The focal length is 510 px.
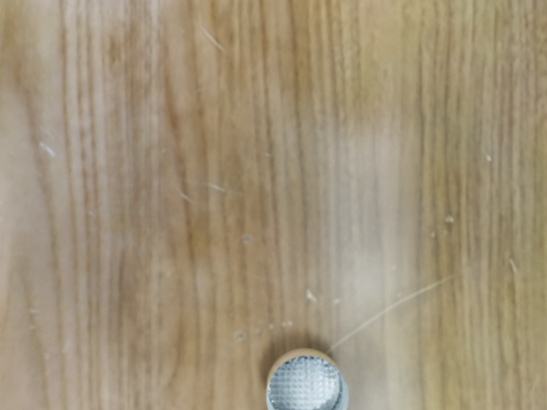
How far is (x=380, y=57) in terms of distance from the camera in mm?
243

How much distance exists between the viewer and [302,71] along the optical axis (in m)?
0.242

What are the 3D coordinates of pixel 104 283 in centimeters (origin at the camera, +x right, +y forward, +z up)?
(-7.9, 23.3, -3.7)

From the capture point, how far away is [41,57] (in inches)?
9.56

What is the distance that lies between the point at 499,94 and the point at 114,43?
0.181m

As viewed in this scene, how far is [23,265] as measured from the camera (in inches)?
9.19

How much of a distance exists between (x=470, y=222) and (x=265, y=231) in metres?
0.095

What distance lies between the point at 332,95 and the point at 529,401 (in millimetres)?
169

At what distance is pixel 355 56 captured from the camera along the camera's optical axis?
0.798ft

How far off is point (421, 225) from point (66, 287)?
16.8 centimetres

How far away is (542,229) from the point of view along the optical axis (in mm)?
236

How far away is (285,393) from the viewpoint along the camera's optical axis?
22.7 cm

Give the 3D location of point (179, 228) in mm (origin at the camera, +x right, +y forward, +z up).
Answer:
(-44, 235, -12)

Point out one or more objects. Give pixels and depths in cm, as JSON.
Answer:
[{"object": "short silvery cylinder", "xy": [290, 389], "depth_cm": 22.8}]

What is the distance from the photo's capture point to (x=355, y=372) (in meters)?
0.229
